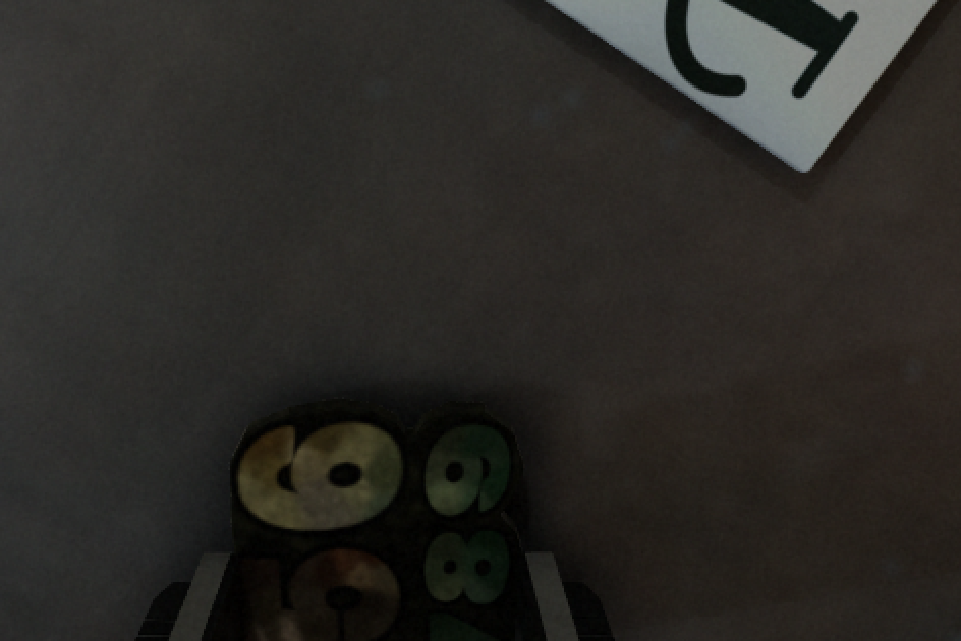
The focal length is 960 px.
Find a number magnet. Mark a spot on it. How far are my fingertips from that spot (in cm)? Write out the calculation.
Where the fingertips would meet: pixel (378, 610), depth ~ 17.4 cm
Number magnet: pixel (408, 536), depth ~ 17.0 cm
Forward = object depth - fingertip depth = 17.0 - 17.4 = -0.4 cm
Right of the fingertips ~ 0.5 cm
Down from the fingertips ~ -1.5 cm
Straight-line distance = sqrt(forward**2 + right**2 + down**2) = sqrt((-0.4)**2 + 0.5**2 + (-1.5)**2) = 1.6 cm
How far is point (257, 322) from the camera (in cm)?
17.0
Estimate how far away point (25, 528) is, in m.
0.177
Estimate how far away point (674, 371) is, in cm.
17.1
